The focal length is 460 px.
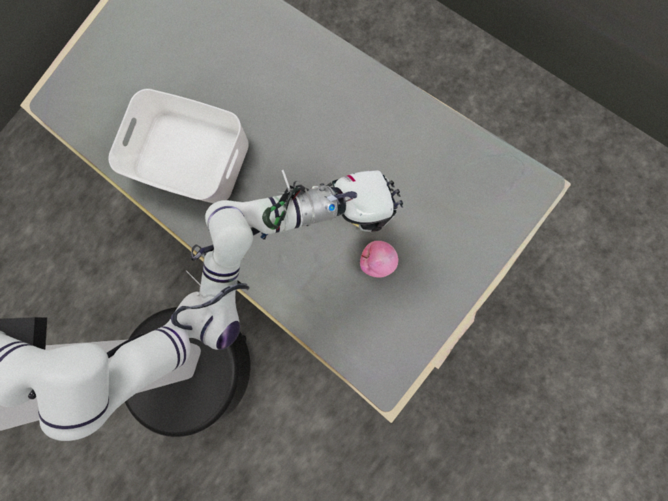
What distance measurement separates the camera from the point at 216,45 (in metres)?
1.15

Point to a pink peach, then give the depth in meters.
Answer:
[376,265], 0.934 meters

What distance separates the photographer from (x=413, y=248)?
3.286 feet

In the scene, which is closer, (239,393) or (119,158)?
(119,158)

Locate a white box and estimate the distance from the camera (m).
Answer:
(168, 136), 1.126 m

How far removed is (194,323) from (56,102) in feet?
2.64

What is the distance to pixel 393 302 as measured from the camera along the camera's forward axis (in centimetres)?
99.1

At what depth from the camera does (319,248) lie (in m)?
1.03

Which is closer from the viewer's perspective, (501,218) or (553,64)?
(501,218)

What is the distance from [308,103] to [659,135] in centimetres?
136.6

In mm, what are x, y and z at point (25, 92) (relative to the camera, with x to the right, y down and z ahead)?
(-1405, -718, 2101)

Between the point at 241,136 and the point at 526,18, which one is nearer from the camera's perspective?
the point at 241,136

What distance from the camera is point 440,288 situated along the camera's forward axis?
0.98 metres

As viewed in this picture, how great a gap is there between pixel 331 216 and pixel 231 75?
0.58 m

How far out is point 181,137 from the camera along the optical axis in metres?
1.12

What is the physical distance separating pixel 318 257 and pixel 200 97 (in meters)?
0.50

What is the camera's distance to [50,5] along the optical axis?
76.46 inches

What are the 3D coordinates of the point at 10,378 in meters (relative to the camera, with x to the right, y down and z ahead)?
(-0.413, 0.164, 0.589)

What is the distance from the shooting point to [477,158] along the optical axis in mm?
1010
